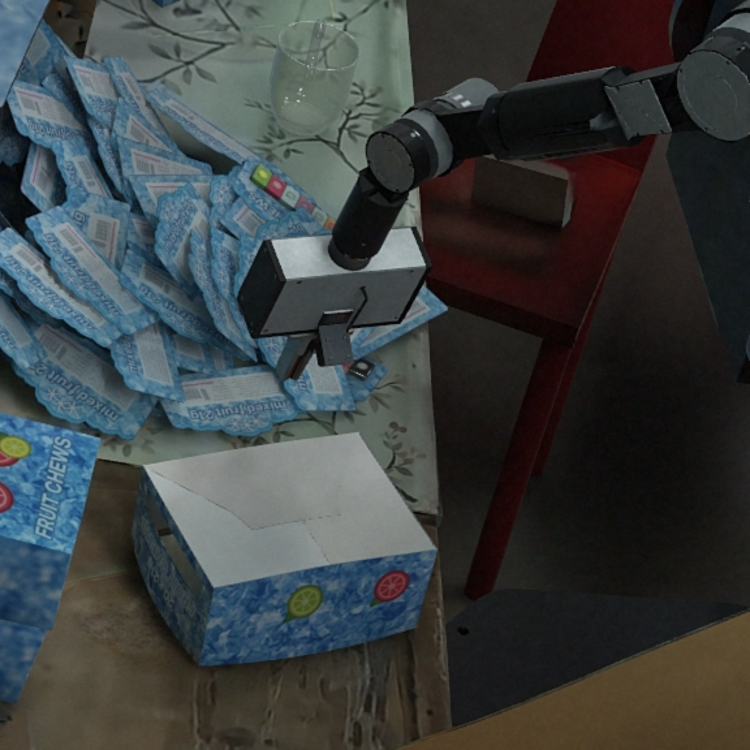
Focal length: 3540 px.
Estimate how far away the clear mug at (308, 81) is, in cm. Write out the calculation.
Physical span ~ 11.8 cm
Endpoints: (294, 133), (325, 23)
Span in pixels = sqrt((325 - 294)**2 + (133 - 23)**2) = 114 px
Depth = focal length * physical span / span in pixels = 3540 * 11.8 / 114 = 366.4 cm
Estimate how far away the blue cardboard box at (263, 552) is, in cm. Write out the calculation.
Physical span ~ 24.5 cm
Endpoints: (142, 573), (421, 526)
Span in pixels = sqrt((421 - 142)**2 + (573 - 526)**2) = 283 px
Depth = focal length * physical span / span in pixels = 3540 * 24.5 / 283 = 306.5 cm
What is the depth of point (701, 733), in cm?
258.0
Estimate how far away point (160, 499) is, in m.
3.034
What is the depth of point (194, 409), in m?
3.247
